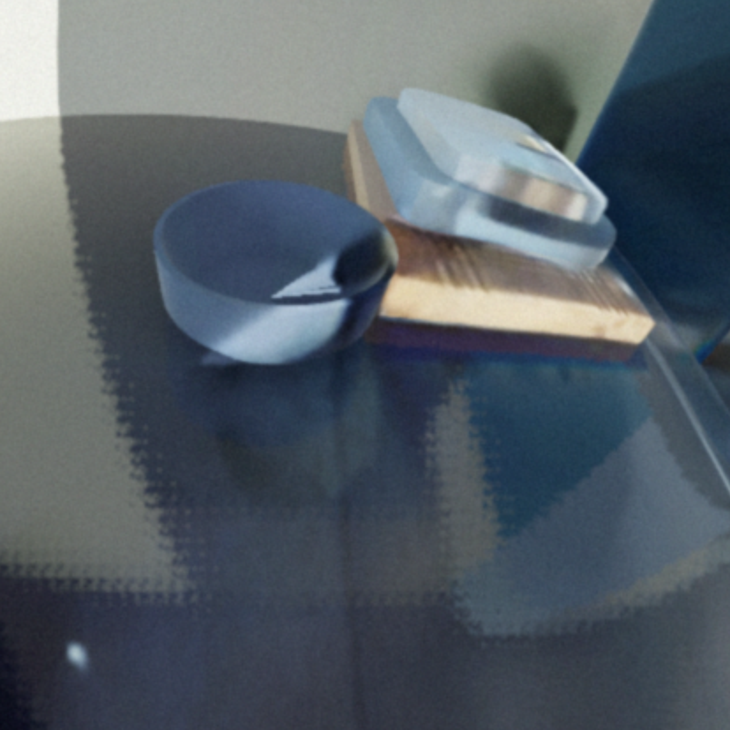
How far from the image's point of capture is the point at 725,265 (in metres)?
0.193

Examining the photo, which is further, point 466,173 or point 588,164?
point 588,164

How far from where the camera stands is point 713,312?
0.662 ft

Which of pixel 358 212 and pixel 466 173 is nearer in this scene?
pixel 358 212

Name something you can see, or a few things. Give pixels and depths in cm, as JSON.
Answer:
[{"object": "light blue box", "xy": [452, 143], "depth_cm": 21.0}, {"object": "blue round container", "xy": [223, 283], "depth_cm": 18.6}]

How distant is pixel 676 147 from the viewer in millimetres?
225

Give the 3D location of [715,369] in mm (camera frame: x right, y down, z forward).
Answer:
(196, 0, 198)

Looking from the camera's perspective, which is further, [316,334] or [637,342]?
[637,342]

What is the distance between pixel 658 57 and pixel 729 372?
0.238m

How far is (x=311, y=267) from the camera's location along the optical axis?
0.681 ft

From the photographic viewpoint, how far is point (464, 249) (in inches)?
8.98

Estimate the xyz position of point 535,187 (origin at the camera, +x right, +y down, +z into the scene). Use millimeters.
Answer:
(90, -95, 214)

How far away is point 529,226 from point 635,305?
0.090 m

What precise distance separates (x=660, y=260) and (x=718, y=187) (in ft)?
0.215

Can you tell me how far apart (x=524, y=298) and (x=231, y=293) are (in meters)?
0.137

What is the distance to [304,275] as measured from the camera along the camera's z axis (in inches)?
7.95

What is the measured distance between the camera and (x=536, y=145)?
270 mm

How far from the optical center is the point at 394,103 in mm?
311
